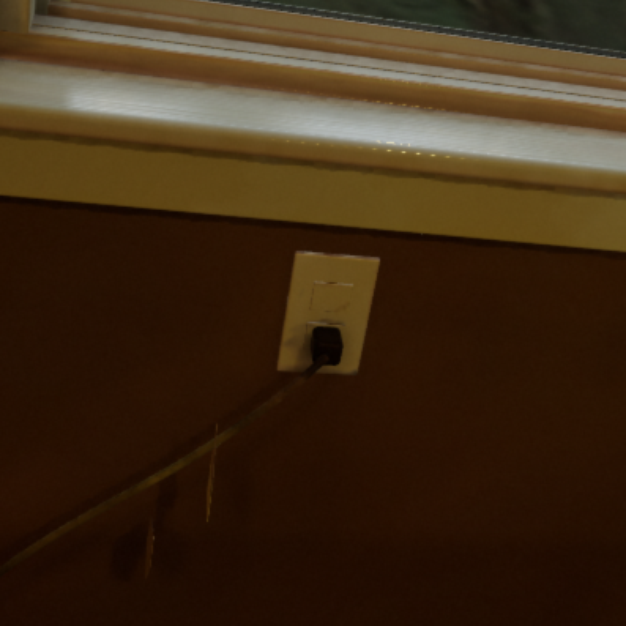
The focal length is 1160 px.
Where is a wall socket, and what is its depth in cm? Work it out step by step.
Location: (328, 290)
Edge pixels: (285, 307), (367, 320)
Size in pixels = sqrt((367 - 285)**2 + (320 - 307)**2) = 83 px
True size ~ 7.1 cm
Distance from the camera = focal length * true size / size in pixels = 1160 * 7.1 / 83 = 99.2 cm
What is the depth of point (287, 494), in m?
1.08
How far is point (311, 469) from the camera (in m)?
1.07
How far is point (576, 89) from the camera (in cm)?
102.1
